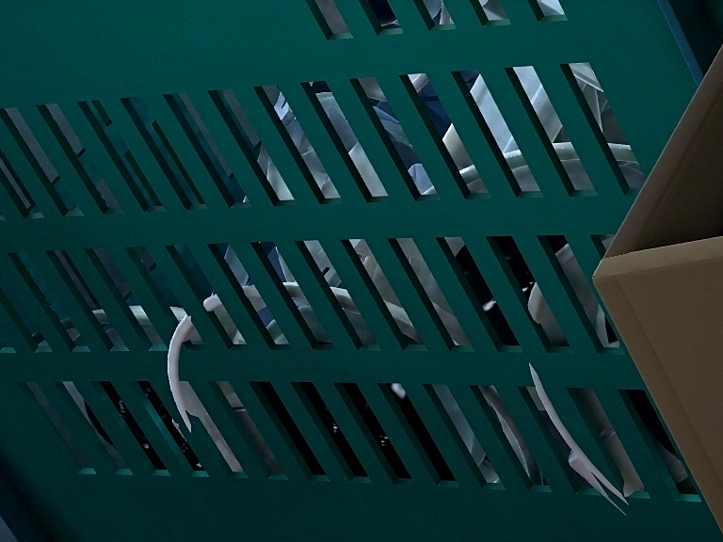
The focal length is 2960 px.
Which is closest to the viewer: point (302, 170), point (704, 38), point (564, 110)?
point (704, 38)

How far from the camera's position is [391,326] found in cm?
88.8

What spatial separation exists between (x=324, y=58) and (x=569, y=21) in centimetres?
9.3

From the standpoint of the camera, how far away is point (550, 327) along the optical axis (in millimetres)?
853

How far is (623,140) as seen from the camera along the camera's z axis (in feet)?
3.472

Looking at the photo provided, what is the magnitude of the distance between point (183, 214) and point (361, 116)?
102 mm

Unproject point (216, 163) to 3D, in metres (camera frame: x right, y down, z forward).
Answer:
(-0.058, -0.043, 1.179)

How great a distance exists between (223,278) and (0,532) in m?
1.208

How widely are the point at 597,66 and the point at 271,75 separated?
0.388 feet

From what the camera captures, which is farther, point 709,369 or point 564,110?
point 564,110

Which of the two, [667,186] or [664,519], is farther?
[664,519]

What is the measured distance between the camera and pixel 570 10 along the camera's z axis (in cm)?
74.6

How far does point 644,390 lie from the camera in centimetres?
83.6

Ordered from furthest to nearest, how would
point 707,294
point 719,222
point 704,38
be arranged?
point 704,38, point 719,222, point 707,294

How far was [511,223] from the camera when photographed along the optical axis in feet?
2.689

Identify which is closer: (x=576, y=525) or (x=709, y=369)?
(x=709, y=369)

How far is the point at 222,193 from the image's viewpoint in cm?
89.0

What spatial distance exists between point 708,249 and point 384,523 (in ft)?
1.983

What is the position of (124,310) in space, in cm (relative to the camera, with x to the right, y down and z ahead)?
(-7.7, 1.3, 96.4)

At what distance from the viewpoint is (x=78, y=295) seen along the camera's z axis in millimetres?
976

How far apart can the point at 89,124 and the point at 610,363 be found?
182mm

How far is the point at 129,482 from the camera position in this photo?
1035mm

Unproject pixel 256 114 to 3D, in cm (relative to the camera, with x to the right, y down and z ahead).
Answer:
(-3.0, -4.5, 85.3)
